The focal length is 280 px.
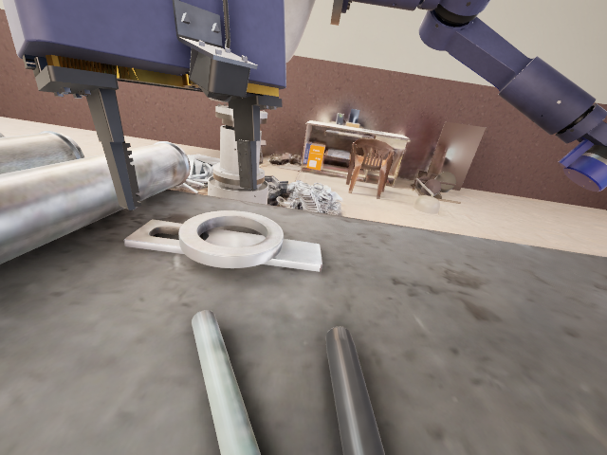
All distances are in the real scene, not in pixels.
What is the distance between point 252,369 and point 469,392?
11.7 centimetres

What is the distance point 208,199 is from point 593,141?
2.077 ft

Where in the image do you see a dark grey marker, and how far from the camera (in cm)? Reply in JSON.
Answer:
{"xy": [351, 415], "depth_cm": 11.5}

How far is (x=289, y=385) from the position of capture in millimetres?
139

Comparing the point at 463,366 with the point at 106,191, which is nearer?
the point at 463,366

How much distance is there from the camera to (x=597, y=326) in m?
0.22

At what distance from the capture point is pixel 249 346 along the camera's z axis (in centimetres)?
15.7

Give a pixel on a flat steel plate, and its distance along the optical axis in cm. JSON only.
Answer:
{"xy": [145, 231], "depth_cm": 24.1}

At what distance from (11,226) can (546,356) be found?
0.35 meters

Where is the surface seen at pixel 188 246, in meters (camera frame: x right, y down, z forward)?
(-0.087, 0.015, 0.211)

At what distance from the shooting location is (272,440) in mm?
116

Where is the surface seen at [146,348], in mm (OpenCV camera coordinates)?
(-83, 64, 147)

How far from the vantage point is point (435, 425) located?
13.2 centimetres

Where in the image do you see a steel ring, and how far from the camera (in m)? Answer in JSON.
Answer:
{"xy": [212, 219], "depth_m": 0.259}

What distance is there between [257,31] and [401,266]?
222mm

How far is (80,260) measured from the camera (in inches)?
8.06

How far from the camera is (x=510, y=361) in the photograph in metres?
0.17

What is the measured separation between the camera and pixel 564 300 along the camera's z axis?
249 mm

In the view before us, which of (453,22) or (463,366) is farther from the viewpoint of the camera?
(453,22)

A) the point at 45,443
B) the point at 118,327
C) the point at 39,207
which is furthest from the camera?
the point at 39,207
